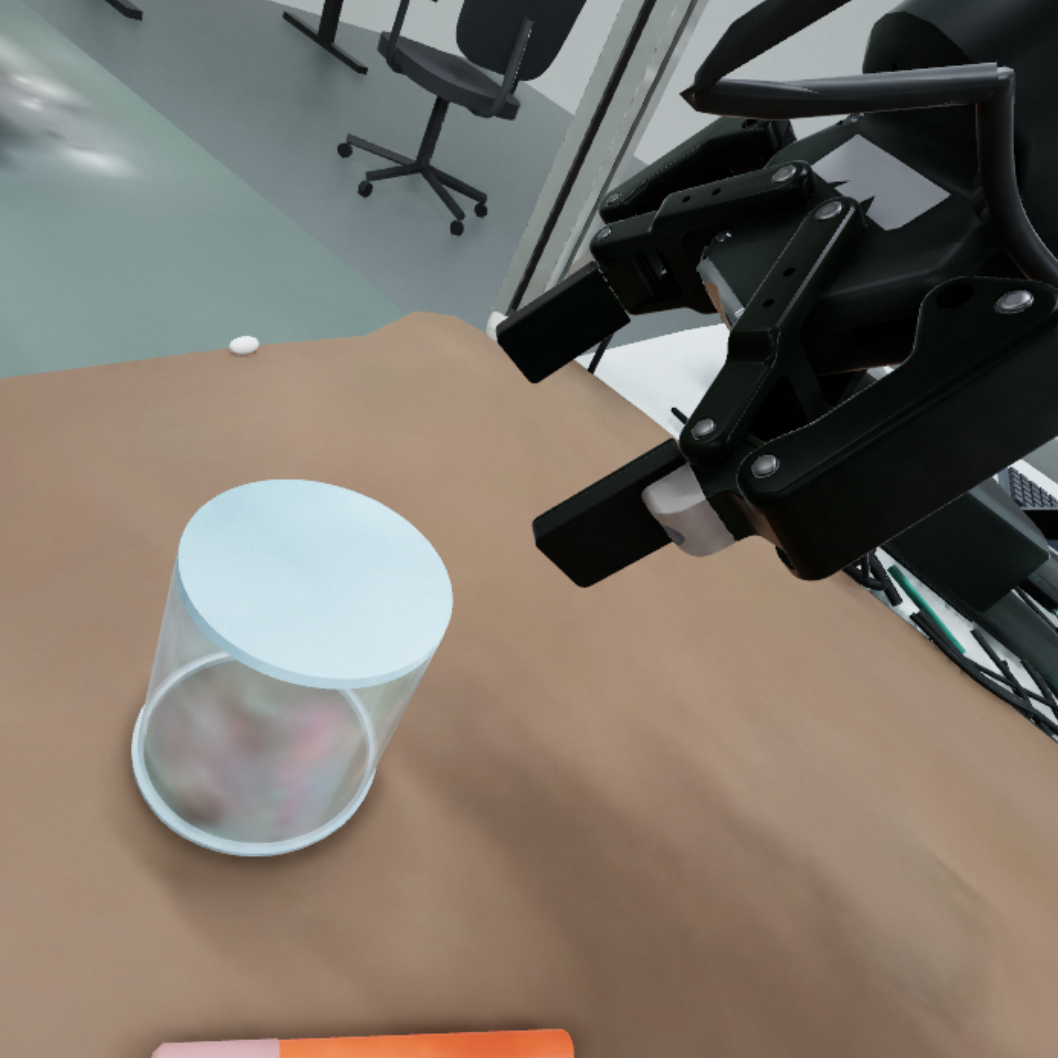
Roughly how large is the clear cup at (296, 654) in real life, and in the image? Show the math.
Real size ≈ 12.8 cm
Edges: (248, 856), (337, 487)
Apparent size = √((337 − 248)² + (856 − 487)²) = 380 px
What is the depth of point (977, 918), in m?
0.383
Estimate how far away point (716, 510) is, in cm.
14.9
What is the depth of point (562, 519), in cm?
16.2
